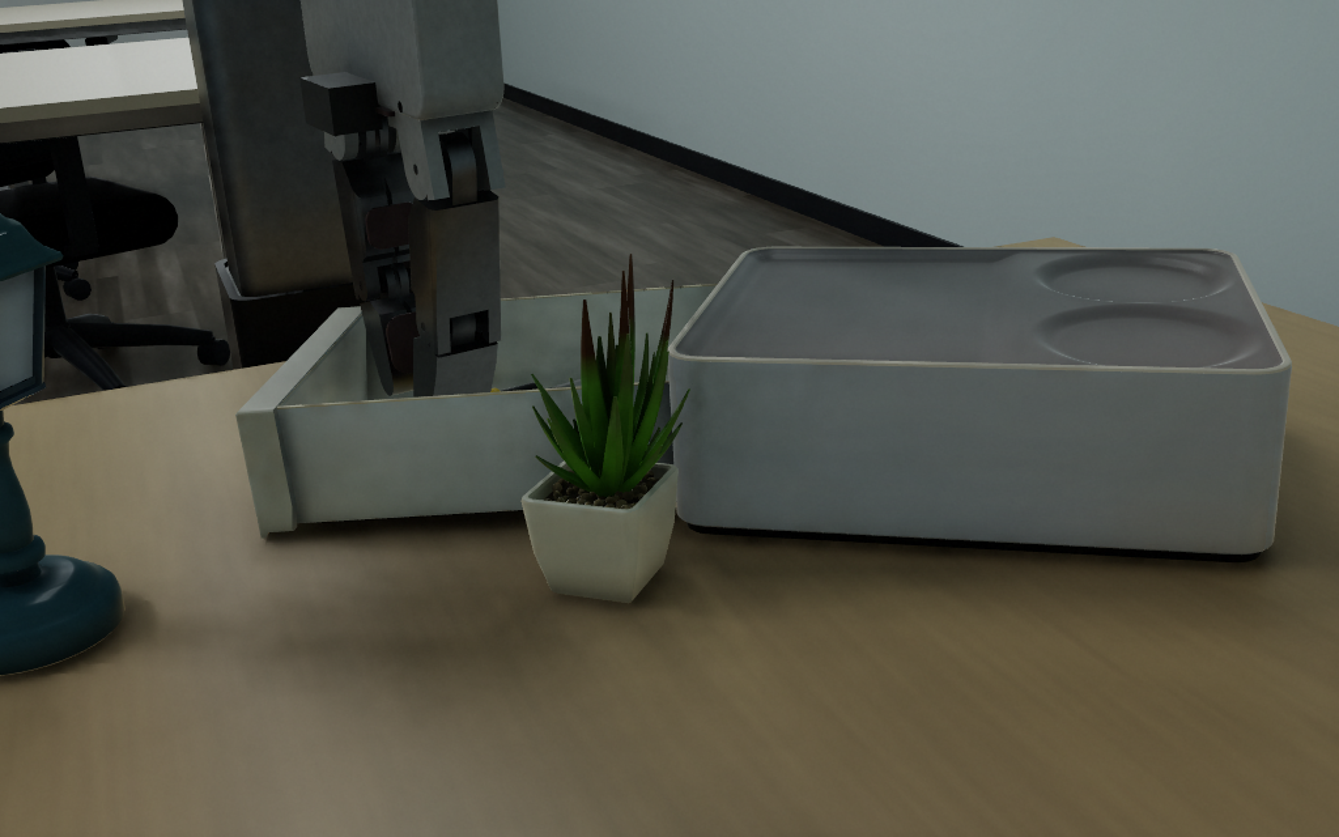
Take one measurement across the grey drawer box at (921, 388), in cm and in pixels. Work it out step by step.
Physical span ~ 25.4 cm
Endpoints: (668, 375), (1287, 409)
Apparent span = sqrt((1287 - 668)**2 + (409 - 375)**2) = 620 px
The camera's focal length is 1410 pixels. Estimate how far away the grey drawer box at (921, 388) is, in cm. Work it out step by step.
Distance = focal length * physical span / apparent span = 1410 * 25.4 / 620 = 57.8 cm
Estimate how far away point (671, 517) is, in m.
0.607
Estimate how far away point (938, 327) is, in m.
0.654
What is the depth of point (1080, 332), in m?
0.634
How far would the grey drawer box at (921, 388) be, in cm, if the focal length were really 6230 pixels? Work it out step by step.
Distance = focal length * physical span / apparent span = 6230 * 25.4 / 620 = 255.2 cm
